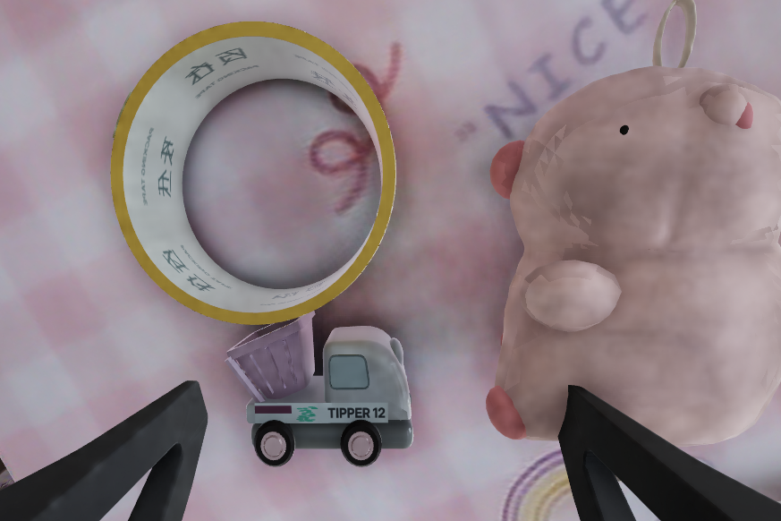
In the camera picture, the jaws need to travel toward the pink plush toy located at (657, 257) by going up.
Centering the tool tip on the grey toy truck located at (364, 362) calls for a sideways translation of 0.4cm left.
Along the gripper's pointing direction, the yellow tape roll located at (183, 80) lies ahead of the fingertips by 6.3cm.
